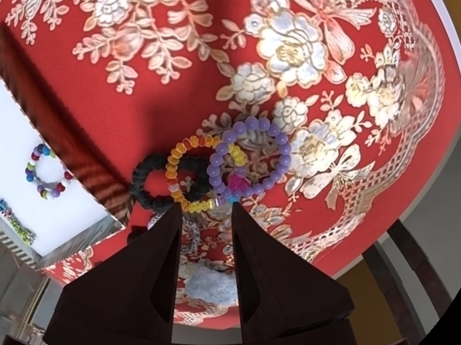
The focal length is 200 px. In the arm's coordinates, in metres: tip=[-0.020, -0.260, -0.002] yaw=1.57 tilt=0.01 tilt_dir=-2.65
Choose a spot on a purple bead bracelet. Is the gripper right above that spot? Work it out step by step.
Purple bead bracelet: at (213, 172)
Going straight down, the gripper lands at: (207, 163)
Offset right in the image ≈ 0.005 m
Offset up in the image ≈ -0.001 m
Image right, in the arm's axes = (cos(yaw), sin(yaw)) = (cos(1.57), sin(1.57)) = (0.001, 1.000)
Image up, in the arm's axes = (-sin(yaw), cos(yaw)) = (-1.000, 0.001)
Move = offset right × image right + offset up × image up = 0.005 × (0.001, 1.000) + (-0.001) × (-1.000, 0.001) = (0.001, 0.005) m
New position = tip + move = (-0.020, -0.260) + (0.001, 0.005) = (-0.019, -0.255) m
Distance to move = √(0.001² + 0.005²) = 0.005 m
Lined up (within 0.02 m)? 0.005 < 0.02, so yes
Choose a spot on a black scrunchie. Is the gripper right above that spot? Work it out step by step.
Black scrunchie: at (137, 189)
Going straight down, the gripper lands at: (207, 163)
Offset right in the image ≈ -0.059 m
Offset up in the image ≈ -0.024 m
Image right, in the arm's axes = (cos(yaw), sin(yaw)) = (cos(1.57), sin(1.57)) = (0.001, 1.000)
Image up, in the arm's axes = (-sin(yaw), cos(yaw)) = (-1.000, 0.001)
Move = offset right × image right + offset up × image up = -0.059 × (0.001, 1.000) + (-0.024) × (-1.000, 0.001) = (0.024, -0.059) m
New position = tip + move = (-0.020, -0.260) + (0.024, -0.059) = (0.004, -0.319) m
Distance to move = √(0.024² + (-0.059)²) = 0.064 m
Lined up (within 0.02 m)? 0.064 ≥ 0.02, so no
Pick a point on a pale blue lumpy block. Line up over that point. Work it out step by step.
Pale blue lumpy block: at (209, 284)
Going straight down, the gripper lands at: (207, 163)
Offset right in the image ≈ 0.002 m
Offset up in the image ≈ -0.146 m
Image right, in the arm's axes = (cos(yaw), sin(yaw)) = (cos(1.57), sin(1.57)) = (0.001, 1.000)
Image up, in the arm's axes = (-sin(yaw), cos(yaw)) = (-1.000, 0.001)
Move = offset right × image right + offset up × image up = 0.002 × (0.001, 1.000) + (-0.146) × (-1.000, 0.001) = (0.146, 0.002) m
New position = tip + move = (-0.020, -0.260) + (0.146, 0.002) = (0.126, -0.258) m
Distance to move = √(0.146² + 0.002²) = 0.146 m
Lined up already (within 0.02 m)? 0.146 ≥ 0.02, so no
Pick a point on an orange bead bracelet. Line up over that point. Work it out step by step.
Orange bead bracelet: at (239, 179)
Going straight down, the gripper lands at: (207, 163)
Offset right in the image ≈ 0.025 m
Offset up in the image ≈ -0.013 m
Image right, in the arm's axes = (cos(yaw), sin(yaw)) = (cos(1.57), sin(1.57)) = (0.001, 1.000)
Image up, in the arm's axes = (-sin(yaw), cos(yaw)) = (-1.000, 0.001)
Move = offset right × image right + offset up × image up = 0.025 × (0.001, 1.000) + (-0.013) × (-1.000, 0.001) = (0.013, 0.025) m
New position = tip + move = (-0.020, -0.260) + (0.013, 0.025) = (-0.007, -0.235) m
Distance to move = √(0.013² + 0.025²) = 0.028 m
Lined up already (within 0.02 m)? 0.028 ≥ 0.02, so no
